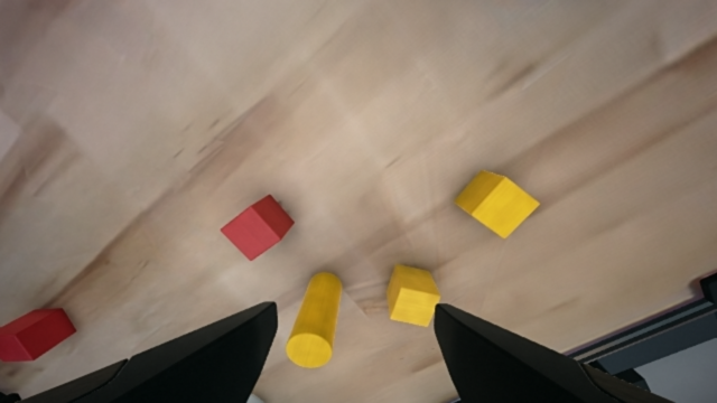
Operator: Now determine: point (215,113) or the red cube located at (16,345), which is farther from the camera?
a) the red cube located at (16,345)
b) point (215,113)
Robot: a) the red cube located at (16,345)
Operator: Is the yellow cylinder located at (310,337) more than 7 centimetres from where the picture was taken?
a) Yes
b) No
Robot: a) Yes
Operator: I want the one farther from the camera, the yellow cube located at (489,203) or point (343,319).
a) point (343,319)
b) the yellow cube located at (489,203)
Robot: a) point (343,319)
Operator: Do you think point (71,190) or point (151,86) is closer to the camera?
a) point (71,190)
b) point (151,86)
Robot: b) point (151,86)
Operator: What's the distance to point (430,138) from the camera position?
a) 30.8 centimetres
b) 14.9 centimetres
c) 21.4 centimetres
Robot: b) 14.9 centimetres
Operator: Next, the distance between the yellow cube located at (489,203) and the red cube located at (16,345).
a) 57.3 centimetres
b) 39.3 centimetres
Robot: b) 39.3 centimetres
Operator: Distance from point (151,86) to point (430,138)?
a) 19.4 centimetres
b) 31.4 centimetres
Robot: a) 19.4 centimetres
Operator: At what distance from the camera does point (222,114) appear?
a) 14.8 centimetres
b) 7.7 centimetres
Robot: a) 14.8 centimetres
